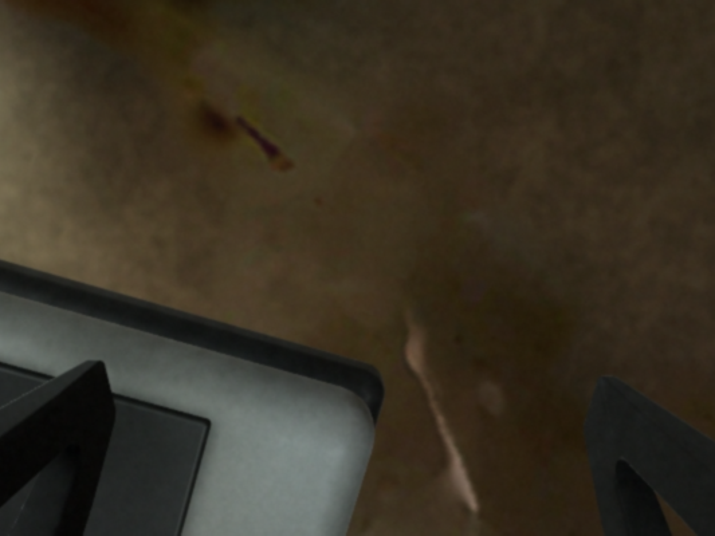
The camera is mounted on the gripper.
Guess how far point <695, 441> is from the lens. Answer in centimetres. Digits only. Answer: 8.8
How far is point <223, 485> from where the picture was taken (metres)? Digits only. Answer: 0.523
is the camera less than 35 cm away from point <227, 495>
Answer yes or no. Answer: No.
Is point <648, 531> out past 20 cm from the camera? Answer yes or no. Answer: No.
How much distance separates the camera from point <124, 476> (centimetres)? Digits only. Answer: 51.5
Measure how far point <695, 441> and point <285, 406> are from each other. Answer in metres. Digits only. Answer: 0.459
